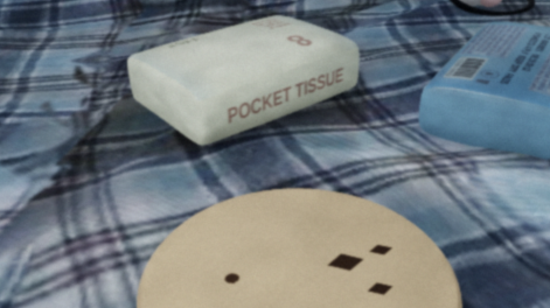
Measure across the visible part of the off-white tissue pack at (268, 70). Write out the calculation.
Physical span ≈ 8.2 cm
Endpoints: (144, 106), (357, 45)
Span in the image = √((357 − 144)² + (106 − 45)²) = 222 px
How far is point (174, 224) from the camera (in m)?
0.153
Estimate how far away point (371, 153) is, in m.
0.178
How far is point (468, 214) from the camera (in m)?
0.150
